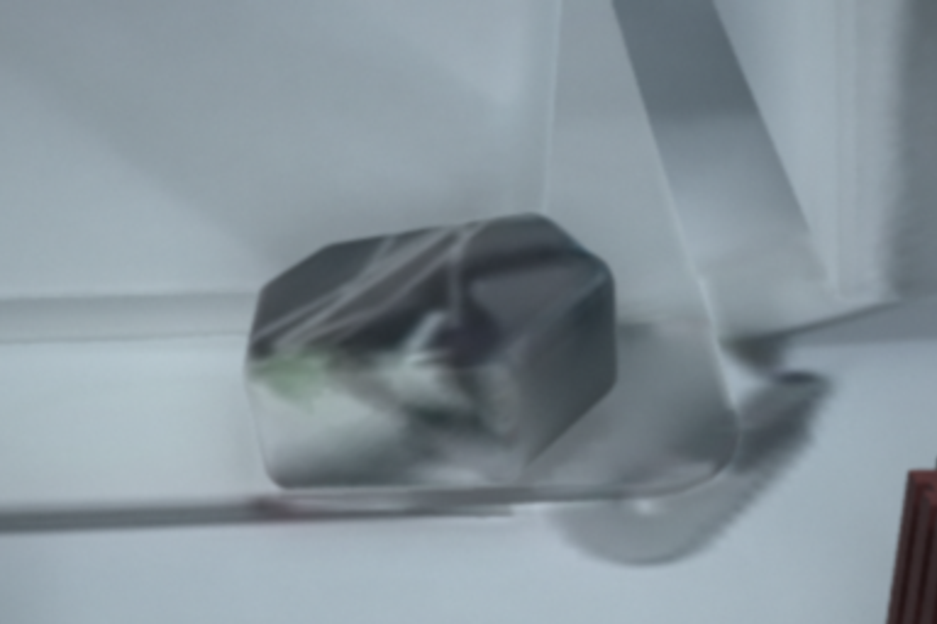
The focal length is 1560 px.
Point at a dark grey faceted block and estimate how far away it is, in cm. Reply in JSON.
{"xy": [418, 381], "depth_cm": 17.8}
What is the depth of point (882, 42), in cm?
20.0
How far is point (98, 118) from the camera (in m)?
0.192
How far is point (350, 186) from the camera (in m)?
0.200
